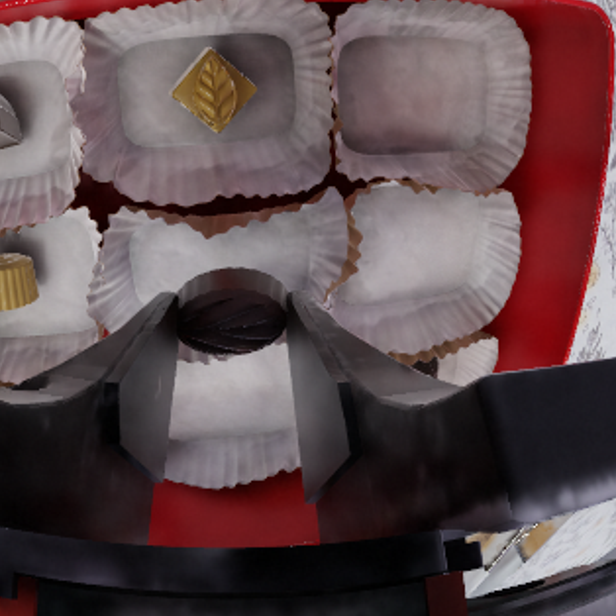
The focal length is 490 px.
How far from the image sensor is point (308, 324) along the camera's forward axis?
11.5 cm

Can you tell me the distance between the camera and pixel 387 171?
0.166 metres

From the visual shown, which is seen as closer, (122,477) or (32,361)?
(122,477)

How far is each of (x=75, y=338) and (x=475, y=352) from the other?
0.181 meters

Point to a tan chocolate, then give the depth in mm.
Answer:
[4, 279], 144 mm

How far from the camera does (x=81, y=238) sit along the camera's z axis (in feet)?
0.541

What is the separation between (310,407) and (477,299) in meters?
0.130

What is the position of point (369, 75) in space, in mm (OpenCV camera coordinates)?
(25, -84, 163)

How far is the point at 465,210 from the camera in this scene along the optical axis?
200 millimetres

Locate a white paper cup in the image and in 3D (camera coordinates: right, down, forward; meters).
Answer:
(432,122), at (0.051, -0.071, 0.178)

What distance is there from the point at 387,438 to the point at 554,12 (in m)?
0.154

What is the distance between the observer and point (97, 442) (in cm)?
7.4

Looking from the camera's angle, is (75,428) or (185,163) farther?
(185,163)

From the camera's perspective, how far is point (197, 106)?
140 mm

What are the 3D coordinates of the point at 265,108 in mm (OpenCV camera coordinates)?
(-14, -70, 160)

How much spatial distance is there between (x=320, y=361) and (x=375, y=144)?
0.110 metres

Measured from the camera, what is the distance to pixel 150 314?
0.116 meters

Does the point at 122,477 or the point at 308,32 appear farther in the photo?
the point at 308,32

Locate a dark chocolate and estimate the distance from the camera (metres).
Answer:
[206, 322], 0.136 metres

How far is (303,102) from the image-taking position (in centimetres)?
15.9
